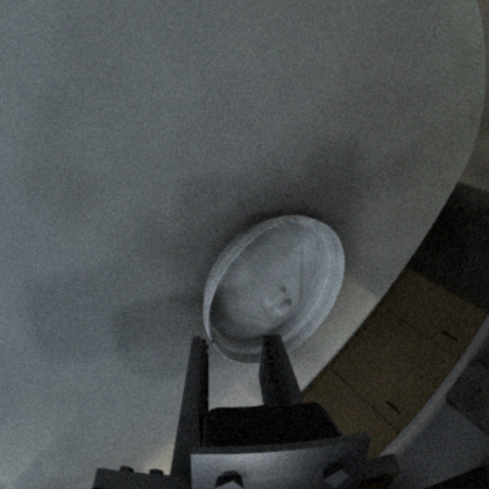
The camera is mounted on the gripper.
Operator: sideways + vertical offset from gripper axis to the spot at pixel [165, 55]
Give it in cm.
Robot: That's 2.9 centimeters left and 12.0 centimeters up.
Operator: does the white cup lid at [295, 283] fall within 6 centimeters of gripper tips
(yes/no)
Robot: no
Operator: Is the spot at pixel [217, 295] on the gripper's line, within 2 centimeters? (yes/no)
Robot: yes
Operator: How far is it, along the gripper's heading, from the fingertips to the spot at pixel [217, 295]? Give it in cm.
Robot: Around 4.9 centimeters forward.
